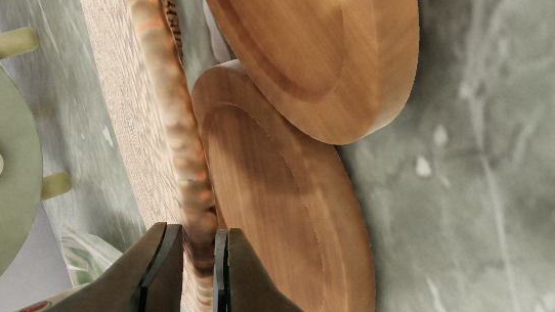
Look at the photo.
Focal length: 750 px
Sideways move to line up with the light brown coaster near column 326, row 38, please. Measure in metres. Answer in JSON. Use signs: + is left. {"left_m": -0.023}
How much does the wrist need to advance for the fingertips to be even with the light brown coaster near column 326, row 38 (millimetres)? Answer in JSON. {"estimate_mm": 29}
